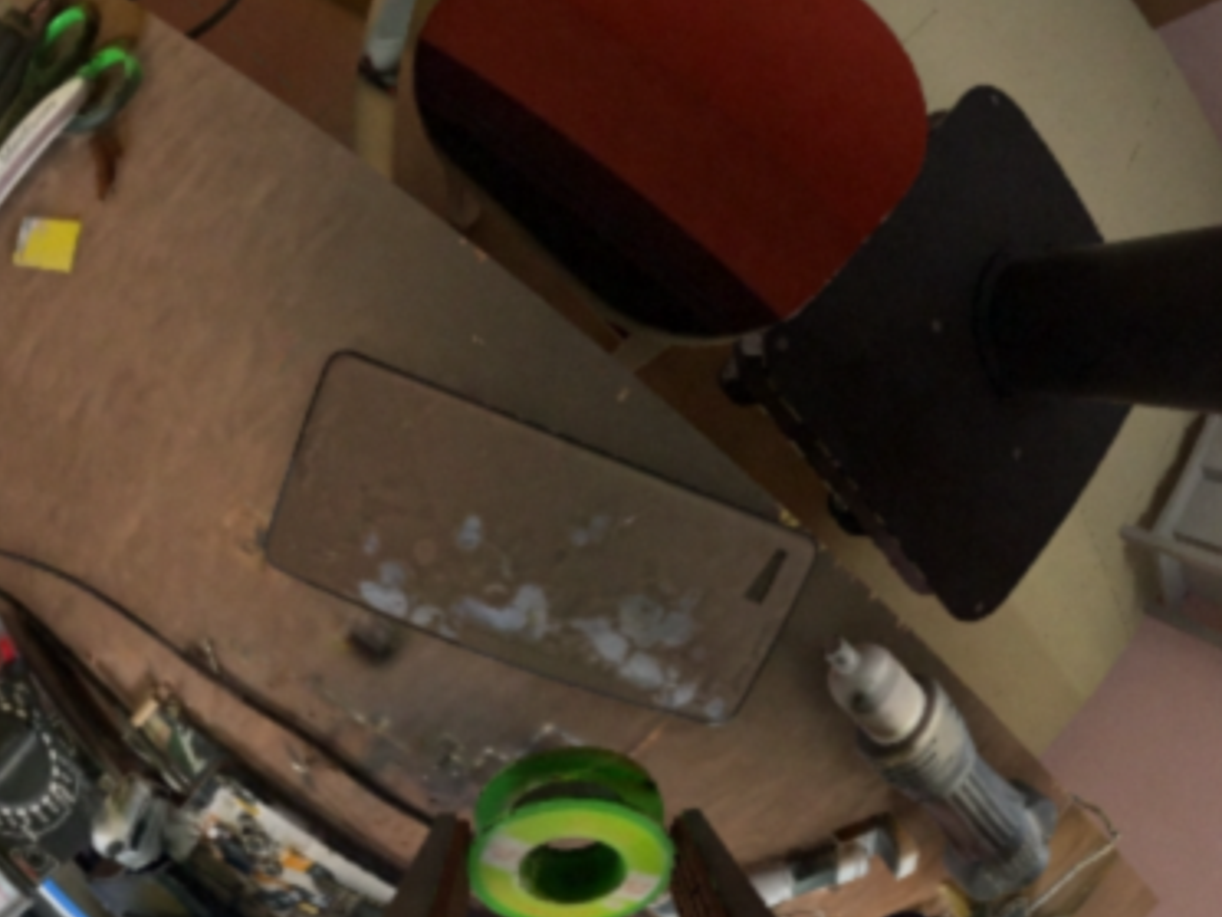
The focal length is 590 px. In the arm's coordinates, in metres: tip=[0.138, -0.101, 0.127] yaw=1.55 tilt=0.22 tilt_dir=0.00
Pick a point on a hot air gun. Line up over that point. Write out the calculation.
Hot air gun: pixel (993, 826)
Going straight down, the gripper lands at: (561, 717)
Gap right in the image ~ 0.175 m
Gap up in the image ~ -0.064 m
Image right, in the arm's axes = (cos(yaw), sin(yaw)) = (cos(1.55), sin(1.55)) = (0.021, 1.000)
Image up, in the arm's axes = (-sin(yaw), cos(yaw)) = (-1.000, 0.021)
Move = gap right * image right + gap up * image up = 0.175 * (0.021, 1.000) + (-0.064) * (-1.000, 0.021) = (0.068, 0.174) m
Target = tip + move = (0.138, -0.101) + (0.068, 0.174) = (0.206, 0.073) m
Length of the move = sqrt(0.068**2 + 0.174**2) = 0.187 m
Lined up before moving (within 0.02 m)? 0.187 >= 0.02, so no
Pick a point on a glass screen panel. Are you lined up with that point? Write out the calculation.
Glass screen panel: pixel (372, 494)
Going straight down, the gripper lands at: (561, 717)
Gap right in the image ~ -0.056 m
Gap up in the image ~ 0.075 m
Image right, in the arm's axes = (cos(yaw), sin(yaw)) = (cos(1.55), sin(1.55)) = (0.021, 1.000)
Image up, in the arm's axes = (-sin(yaw), cos(yaw)) = (-1.000, 0.021)
Move = gap right * image right + gap up * image up = -0.056 * (0.021, 1.000) + 0.075 * (-1.000, 0.021) = (-0.076, -0.054) m
Target = tip + move = (0.138, -0.101) + (-0.076, -0.054) = (0.062, -0.155) m
Length of the move = sqrt((-0.076)**2 + (-0.054)**2) = 0.093 m
Lined up (within 0.02 m)? 0.093 >= 0.02, so no
